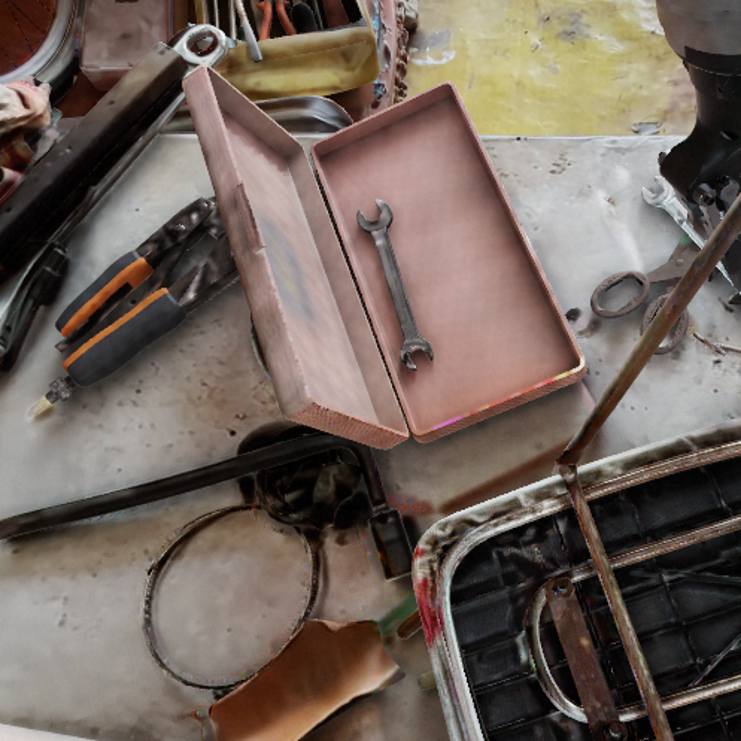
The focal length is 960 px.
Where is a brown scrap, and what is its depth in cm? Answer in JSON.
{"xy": [351, 664], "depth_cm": 53.5}
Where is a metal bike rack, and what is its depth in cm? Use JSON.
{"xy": [574, 679], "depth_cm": 45.8}
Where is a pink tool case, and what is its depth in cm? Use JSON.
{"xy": [392, 154], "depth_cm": 69.7}
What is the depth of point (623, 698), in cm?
46.5
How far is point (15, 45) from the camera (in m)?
1.171
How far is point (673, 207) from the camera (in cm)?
63.2
